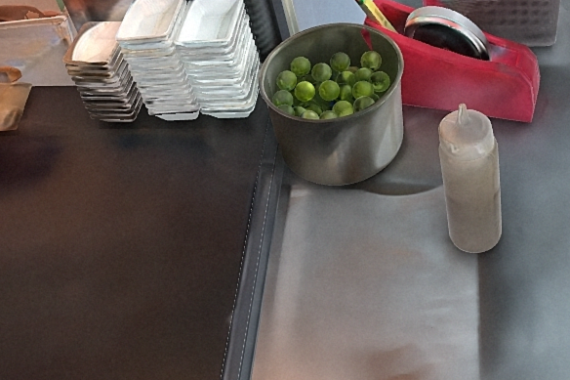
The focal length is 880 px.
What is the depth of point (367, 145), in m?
0.93
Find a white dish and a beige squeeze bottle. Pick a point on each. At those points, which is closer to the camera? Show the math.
White dish: pixel (220, 13), depth ≈ 100.1 cm
Beige squeeze bottle: pixel (476, 233), depth ≈ 84.9 cm
Comparison: 84.9 < 100.1
Closer to the camera: beige squeeze bottle
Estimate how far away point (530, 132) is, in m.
0.96
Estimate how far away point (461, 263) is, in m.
0.87
